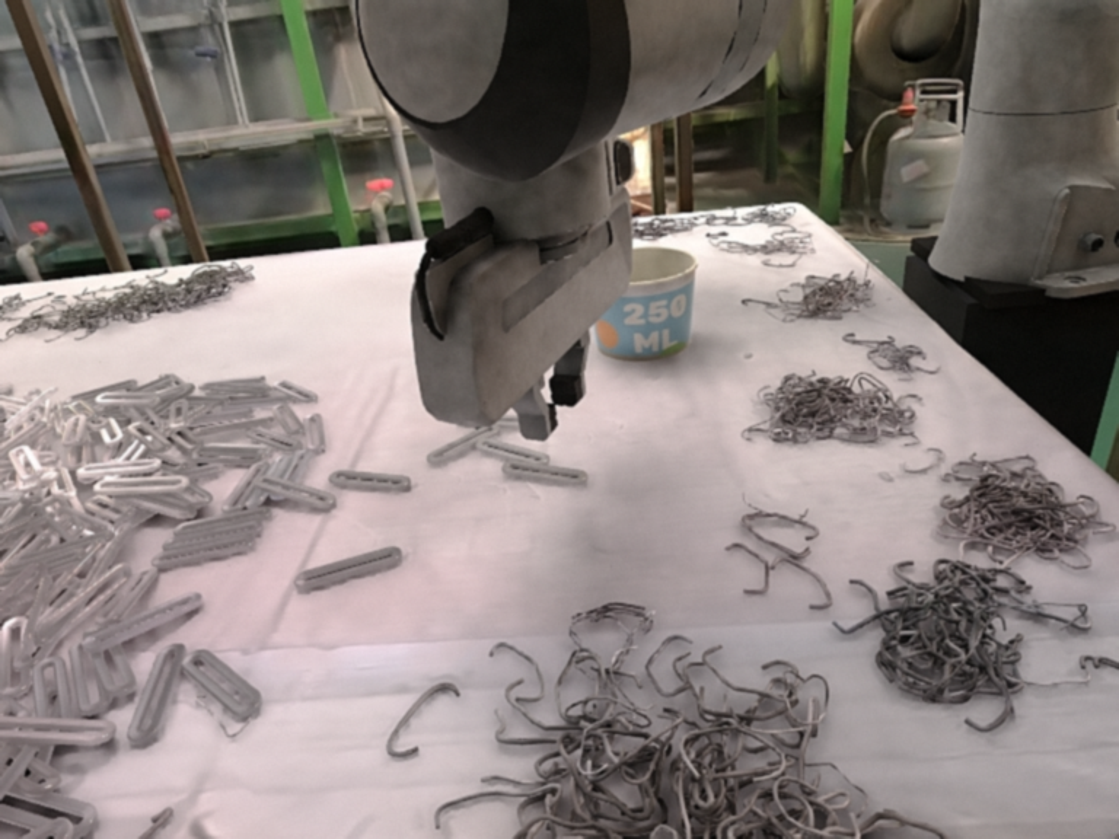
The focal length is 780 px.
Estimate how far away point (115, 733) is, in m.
0.349
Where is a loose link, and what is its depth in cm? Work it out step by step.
Position in the image: (297, 583)
Endpoints: (294, 583), (401, 552)
Span in the image = √((401 − 294)² + (583 − 552)²) = 111 px
Actual span ≈ 5.9 cm
Depth = focal length × actual span ÷ span in the image = 780 × 5.9 ÷ 111 = 41.5 cm
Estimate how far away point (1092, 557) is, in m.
0.383
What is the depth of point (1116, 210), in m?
0.643
